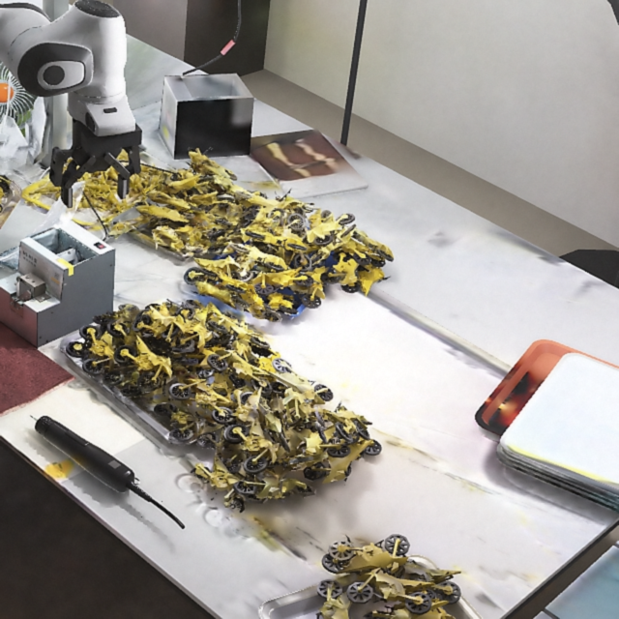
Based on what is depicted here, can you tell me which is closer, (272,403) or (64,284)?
(272,403)

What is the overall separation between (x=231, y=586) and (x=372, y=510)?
286mm

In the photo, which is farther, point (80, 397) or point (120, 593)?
point (120, 593)

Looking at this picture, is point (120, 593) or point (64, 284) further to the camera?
point (120, 593)

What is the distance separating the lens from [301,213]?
8.754 feet

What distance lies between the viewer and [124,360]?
2.343 meters

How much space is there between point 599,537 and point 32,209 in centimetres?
131.8

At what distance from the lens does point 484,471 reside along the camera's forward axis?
225.8 centimetres

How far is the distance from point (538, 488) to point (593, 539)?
0.429 feet

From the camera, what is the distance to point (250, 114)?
3012mm

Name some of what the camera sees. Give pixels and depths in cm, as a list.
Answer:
- motorcycle (396, 591): 192.0 cm
- black electric screwdriver (95, 456): 212.0 cm

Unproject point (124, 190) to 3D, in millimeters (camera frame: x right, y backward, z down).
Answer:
(-303, -2224, -196)

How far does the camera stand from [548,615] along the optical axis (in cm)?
202.2

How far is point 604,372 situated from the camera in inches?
96.18

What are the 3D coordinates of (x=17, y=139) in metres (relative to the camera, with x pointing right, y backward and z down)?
(-0.608, -2.834, -0.354)

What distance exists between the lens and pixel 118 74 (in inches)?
81.66

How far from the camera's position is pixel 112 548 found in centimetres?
303.8

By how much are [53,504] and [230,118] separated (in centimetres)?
97.4
